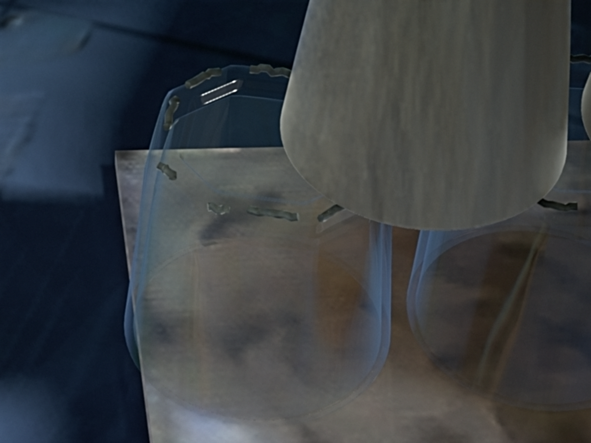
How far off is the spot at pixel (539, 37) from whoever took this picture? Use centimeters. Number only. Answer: 47
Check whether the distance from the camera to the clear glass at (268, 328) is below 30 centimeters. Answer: no
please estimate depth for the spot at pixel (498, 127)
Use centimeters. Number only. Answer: 48
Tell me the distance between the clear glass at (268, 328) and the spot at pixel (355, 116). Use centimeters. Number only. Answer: 6
